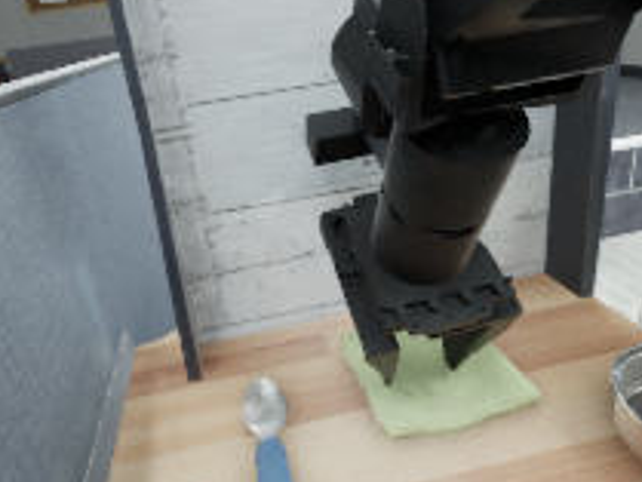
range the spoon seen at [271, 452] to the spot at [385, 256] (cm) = 13.7
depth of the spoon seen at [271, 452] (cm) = 29.7
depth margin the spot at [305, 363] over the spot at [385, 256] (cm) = 11.3
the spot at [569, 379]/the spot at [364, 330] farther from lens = spot at [569, 379]
